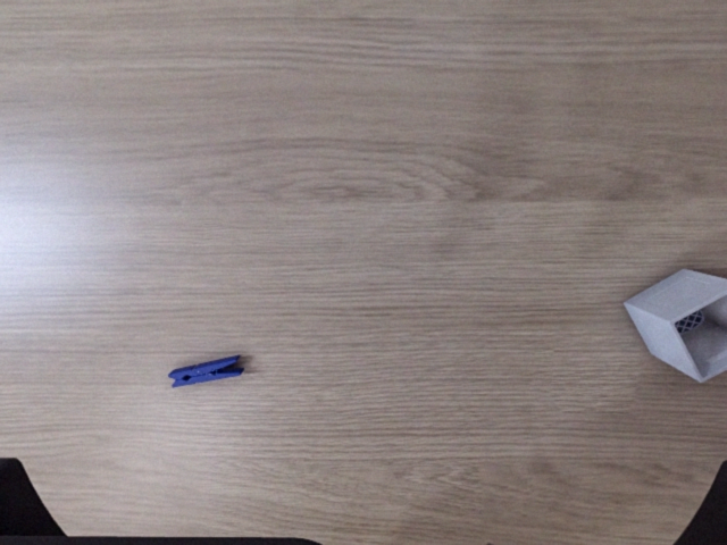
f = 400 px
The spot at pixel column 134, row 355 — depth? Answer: It's roughly 25.7 cm from the lens.
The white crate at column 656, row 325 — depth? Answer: It's roughly 21.7 cm from the lens.
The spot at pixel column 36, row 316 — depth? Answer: It's roughly 25.4 cm from the lens.
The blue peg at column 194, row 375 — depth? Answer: It's roughly 24.9 cm from the lens.
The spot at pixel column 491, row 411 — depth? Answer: It's roughly 25.6 cm from the lens.
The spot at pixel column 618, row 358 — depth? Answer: It's roughly 24.7 cm from the lens.
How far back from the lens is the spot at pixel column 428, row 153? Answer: Roughly 22.8 cm from the viewpoint.
